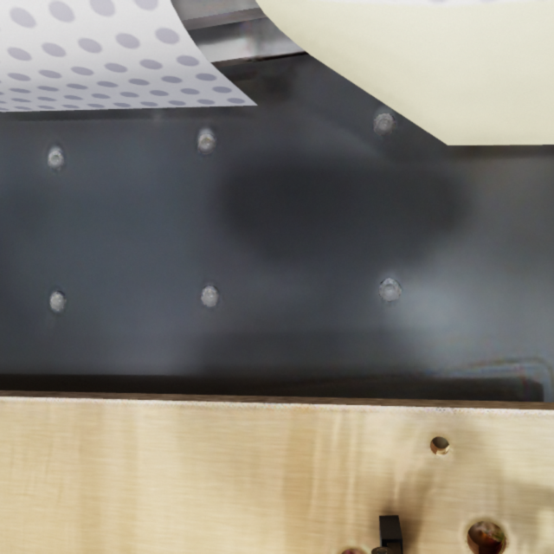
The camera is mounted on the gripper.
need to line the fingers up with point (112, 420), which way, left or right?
Left.
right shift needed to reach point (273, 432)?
No.
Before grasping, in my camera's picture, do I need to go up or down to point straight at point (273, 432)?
Up.
